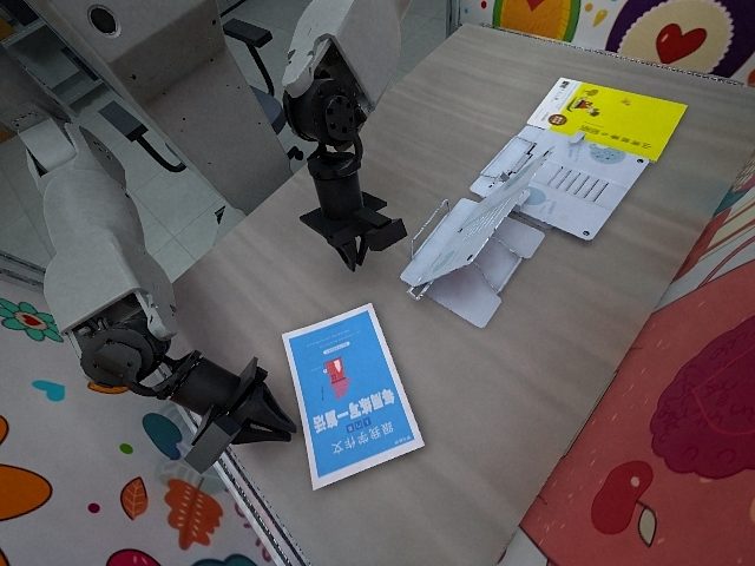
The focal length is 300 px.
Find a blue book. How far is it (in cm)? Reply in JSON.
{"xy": [342, 377], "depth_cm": 46.0}
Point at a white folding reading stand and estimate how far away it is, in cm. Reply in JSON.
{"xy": [488, 252], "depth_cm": 52.4}
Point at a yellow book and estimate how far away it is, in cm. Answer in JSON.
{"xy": [606, 112], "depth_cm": 60.7}
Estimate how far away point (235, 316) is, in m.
0.56
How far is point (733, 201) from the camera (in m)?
0.46
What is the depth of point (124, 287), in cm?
33.8
